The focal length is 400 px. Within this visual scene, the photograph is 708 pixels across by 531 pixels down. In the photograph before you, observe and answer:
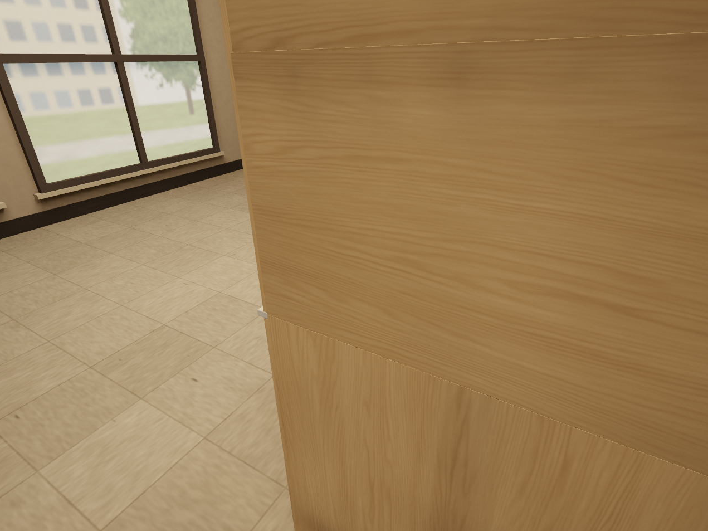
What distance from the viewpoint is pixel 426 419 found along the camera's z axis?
1.456ft

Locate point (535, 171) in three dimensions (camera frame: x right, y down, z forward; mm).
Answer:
(130, -67, 287)

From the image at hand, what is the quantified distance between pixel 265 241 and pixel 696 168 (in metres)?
0.38

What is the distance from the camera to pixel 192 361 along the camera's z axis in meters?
1.48

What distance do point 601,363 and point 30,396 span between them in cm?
166.5

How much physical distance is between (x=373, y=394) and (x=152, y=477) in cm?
90.7

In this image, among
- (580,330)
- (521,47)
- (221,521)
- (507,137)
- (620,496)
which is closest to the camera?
(521,47)

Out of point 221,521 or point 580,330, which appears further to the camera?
point 221,521

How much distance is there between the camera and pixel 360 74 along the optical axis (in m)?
0.33

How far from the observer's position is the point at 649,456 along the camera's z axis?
32.7 centimetres

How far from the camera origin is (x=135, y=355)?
59.76 inches

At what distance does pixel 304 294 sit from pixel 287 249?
2.21 inches

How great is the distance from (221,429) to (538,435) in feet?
3.45

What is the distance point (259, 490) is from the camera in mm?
1026

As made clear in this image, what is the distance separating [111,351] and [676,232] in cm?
174.8

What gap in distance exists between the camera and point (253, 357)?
1.49m

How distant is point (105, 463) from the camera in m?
1.10

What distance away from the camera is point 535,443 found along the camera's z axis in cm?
38.1

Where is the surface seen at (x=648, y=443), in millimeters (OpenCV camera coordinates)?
(237, 143, 323)

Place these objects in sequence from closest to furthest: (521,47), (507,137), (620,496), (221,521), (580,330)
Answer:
(521,47) < (507,137) < (580,330) < (620,496) < (221,521)

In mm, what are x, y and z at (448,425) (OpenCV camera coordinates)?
(101, 172, 431)

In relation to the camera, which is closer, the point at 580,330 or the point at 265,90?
the point at 580,330

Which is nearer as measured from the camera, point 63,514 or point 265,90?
point 265,90
